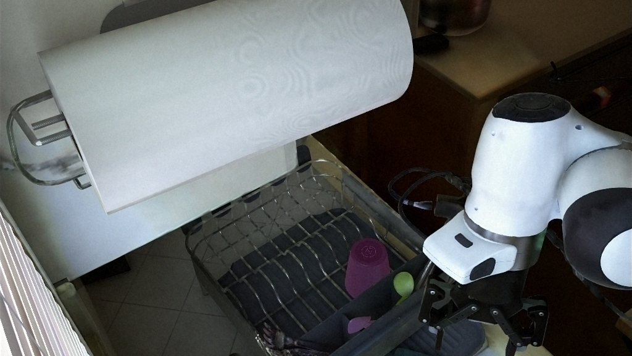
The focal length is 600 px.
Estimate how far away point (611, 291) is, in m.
2.090
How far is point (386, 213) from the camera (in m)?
1.039
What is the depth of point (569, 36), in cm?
156.2
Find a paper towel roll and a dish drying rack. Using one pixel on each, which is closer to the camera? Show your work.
Paper towel roll: pixel (199, 118), depth: about 43.8 cm
Dish drying rack: pixel (408, 239), depth: about 102.5 cm
Comparison: 43.8 < 102.5
Answer: paper towel roll
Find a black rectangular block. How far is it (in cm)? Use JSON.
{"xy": [436, 38], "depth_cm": 155.0}
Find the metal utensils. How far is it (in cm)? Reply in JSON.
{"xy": [278, 345], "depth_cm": 78.2}
